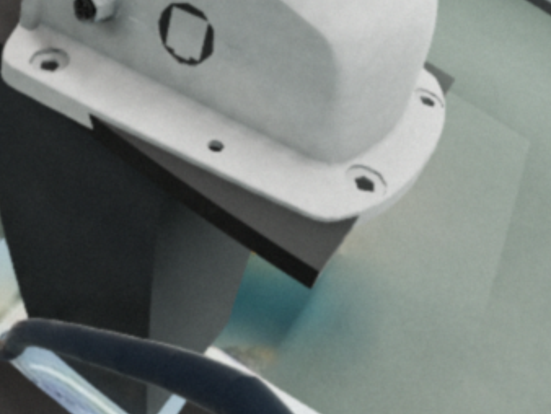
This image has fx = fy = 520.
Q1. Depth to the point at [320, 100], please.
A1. Roughly 6.6 in

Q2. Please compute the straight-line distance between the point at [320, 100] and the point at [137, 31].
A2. Roughly 2.9 in

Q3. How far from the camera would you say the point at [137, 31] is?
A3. Roughly 7.1 in

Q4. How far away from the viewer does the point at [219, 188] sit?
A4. Roughly 6.8 in

